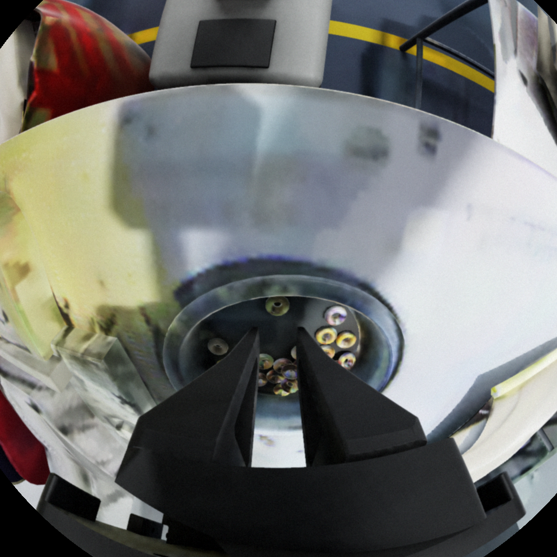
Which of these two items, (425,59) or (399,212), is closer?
(399,212)

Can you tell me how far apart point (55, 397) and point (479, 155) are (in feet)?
0.767

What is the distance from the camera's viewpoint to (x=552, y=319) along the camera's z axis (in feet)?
0.355

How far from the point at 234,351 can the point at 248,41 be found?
2.171 feet

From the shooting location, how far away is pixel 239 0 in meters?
0.320

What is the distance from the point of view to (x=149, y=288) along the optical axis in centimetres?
8.7

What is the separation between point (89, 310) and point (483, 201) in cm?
18.0

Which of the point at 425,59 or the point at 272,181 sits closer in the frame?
the point at 272,181

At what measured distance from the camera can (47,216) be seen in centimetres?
7.2

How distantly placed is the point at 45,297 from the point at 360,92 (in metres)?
0.879

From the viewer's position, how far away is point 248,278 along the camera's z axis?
8.5 cm

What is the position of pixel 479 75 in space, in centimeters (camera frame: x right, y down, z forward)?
(80.2, -79.2, 48.9)

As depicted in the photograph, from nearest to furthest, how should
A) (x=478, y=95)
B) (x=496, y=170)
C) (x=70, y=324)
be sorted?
(x=496, y=170), (x=70, y=324), (x=478, y=95)

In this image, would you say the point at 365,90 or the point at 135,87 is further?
the point at 365,90

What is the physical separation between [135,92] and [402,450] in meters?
0.858

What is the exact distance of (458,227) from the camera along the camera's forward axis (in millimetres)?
75

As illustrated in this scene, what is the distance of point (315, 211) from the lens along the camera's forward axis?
7.4cm

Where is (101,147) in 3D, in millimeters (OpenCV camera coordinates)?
(-62, -43, 61)

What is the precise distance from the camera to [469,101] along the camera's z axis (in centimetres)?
55.9

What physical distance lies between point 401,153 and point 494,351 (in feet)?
0.482

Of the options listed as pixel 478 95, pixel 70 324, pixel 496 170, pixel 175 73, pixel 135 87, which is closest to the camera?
pixel 496 170

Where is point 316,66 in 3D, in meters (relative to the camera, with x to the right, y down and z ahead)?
(0.088, -0.507, 0.428)

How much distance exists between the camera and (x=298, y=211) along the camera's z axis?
0.074m
